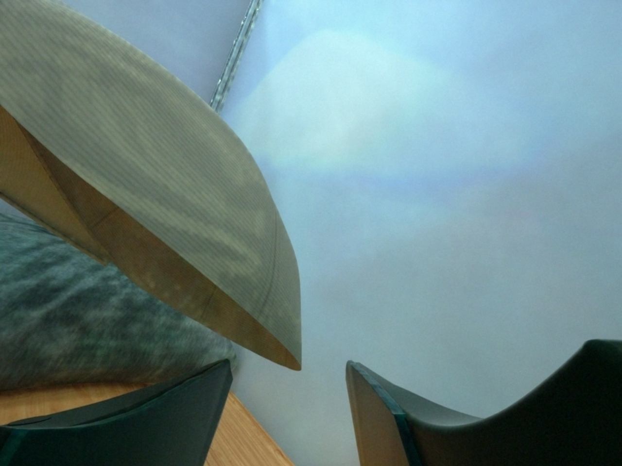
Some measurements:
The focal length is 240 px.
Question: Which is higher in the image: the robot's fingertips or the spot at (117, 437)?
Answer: the robot's fingertips

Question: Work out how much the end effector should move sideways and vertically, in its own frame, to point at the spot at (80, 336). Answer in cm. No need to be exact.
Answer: 27 centimetres to the left, then 14 centimetres down

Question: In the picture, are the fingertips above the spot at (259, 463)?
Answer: yes

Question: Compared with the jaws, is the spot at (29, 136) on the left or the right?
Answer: left

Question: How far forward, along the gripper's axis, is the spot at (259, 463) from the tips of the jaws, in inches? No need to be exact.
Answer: about 3 inches

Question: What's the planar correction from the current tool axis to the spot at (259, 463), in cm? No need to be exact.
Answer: 5 centimetres to the left, then 28 centimetres down

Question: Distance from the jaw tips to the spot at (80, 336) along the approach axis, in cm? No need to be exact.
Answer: about 15 centimetres

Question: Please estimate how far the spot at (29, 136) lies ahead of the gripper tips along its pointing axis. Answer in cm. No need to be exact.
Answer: about 8 centimetres

